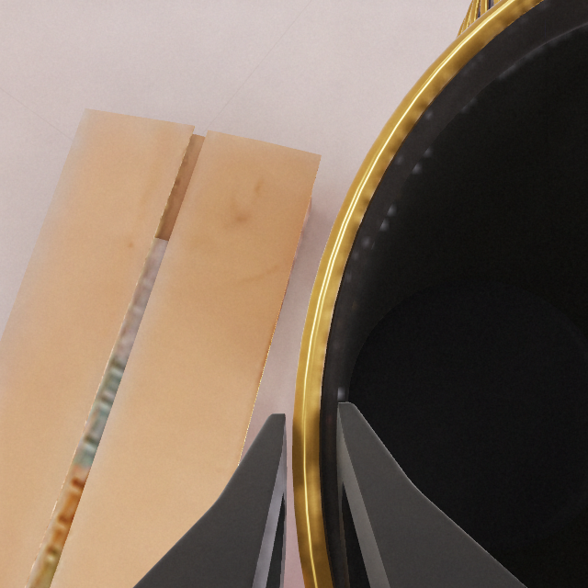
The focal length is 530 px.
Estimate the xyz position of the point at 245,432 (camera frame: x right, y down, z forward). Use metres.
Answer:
(-0.063, 0.181, 0.700)

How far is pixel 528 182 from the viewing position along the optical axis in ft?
0.76

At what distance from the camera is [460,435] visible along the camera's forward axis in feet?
1.18

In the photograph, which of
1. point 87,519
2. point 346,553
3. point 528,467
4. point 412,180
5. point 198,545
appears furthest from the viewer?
point 87,519

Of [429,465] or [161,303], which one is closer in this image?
[429,465]

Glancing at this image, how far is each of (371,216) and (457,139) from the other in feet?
0.18

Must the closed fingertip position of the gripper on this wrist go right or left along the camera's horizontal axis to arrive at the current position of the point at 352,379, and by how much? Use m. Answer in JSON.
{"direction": "right", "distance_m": 0.036}

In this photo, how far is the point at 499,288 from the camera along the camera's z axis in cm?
37.2

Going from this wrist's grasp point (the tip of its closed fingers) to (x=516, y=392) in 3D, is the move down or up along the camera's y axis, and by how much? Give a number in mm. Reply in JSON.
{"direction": "down", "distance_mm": 39}

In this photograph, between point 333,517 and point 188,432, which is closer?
point 333,517

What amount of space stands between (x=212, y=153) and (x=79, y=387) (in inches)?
14.12

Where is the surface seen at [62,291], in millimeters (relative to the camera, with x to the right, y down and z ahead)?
(-319, -3, 734)

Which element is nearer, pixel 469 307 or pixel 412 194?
pixel 412 194

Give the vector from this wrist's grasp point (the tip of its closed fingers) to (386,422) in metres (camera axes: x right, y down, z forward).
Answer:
(0.059, 0.058, 0.250)

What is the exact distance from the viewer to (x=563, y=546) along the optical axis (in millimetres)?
323

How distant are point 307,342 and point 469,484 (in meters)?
0.30

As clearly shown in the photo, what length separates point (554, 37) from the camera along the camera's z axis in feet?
0.44

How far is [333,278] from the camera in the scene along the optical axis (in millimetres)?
104

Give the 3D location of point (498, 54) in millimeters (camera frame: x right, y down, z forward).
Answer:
(47, -56, 124)

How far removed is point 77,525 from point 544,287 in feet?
1.98

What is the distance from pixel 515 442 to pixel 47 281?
636 mm

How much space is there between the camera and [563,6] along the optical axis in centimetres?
12.4

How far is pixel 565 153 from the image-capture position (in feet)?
0.69

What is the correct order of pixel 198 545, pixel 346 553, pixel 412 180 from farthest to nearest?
pixel 412 180 → pixel 346 553 → pixel 198 545

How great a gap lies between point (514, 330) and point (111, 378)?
530mm

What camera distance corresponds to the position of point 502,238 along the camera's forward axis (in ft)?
0.98

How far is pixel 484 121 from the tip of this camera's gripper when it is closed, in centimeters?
10.4
